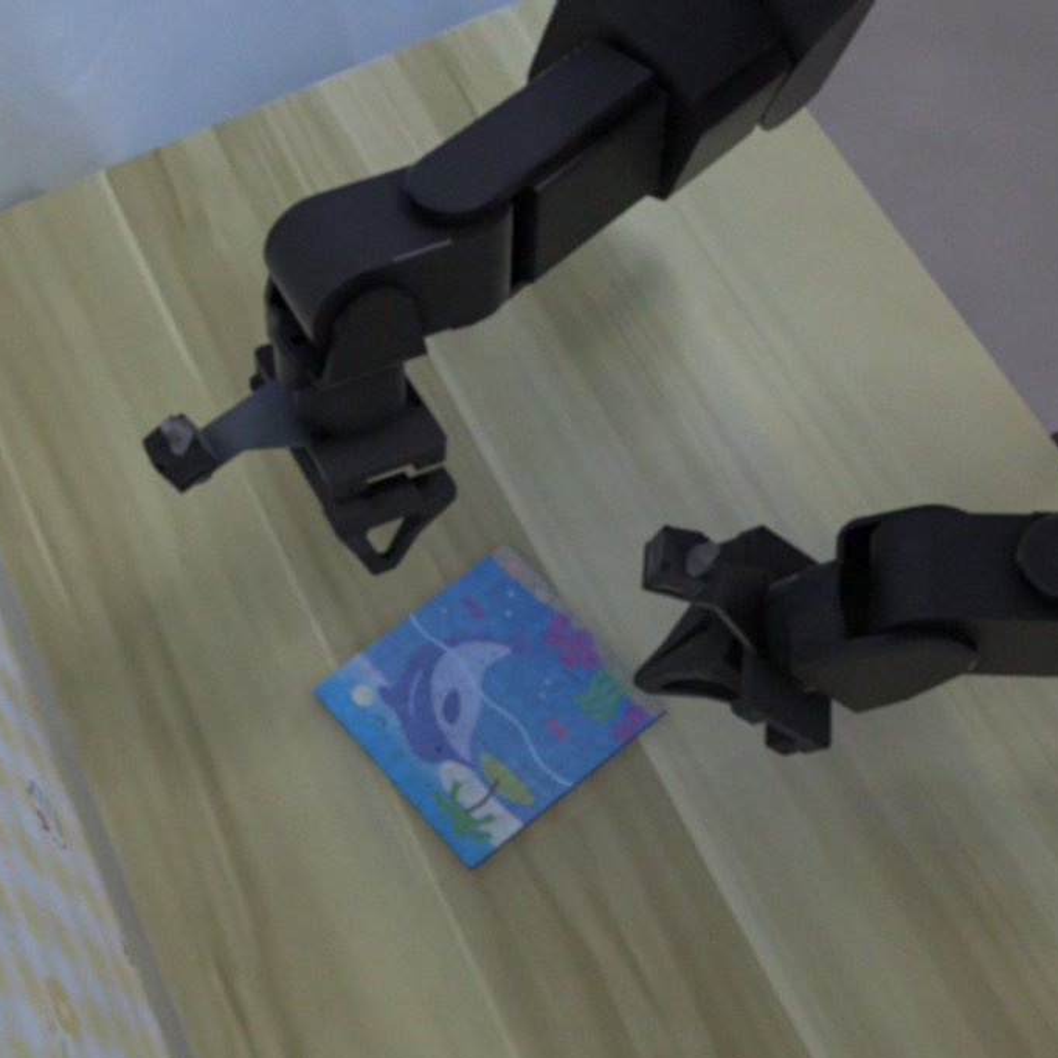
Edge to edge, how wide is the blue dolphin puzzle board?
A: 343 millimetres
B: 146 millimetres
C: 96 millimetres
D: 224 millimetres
B
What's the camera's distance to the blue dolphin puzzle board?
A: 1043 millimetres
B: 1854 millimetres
A
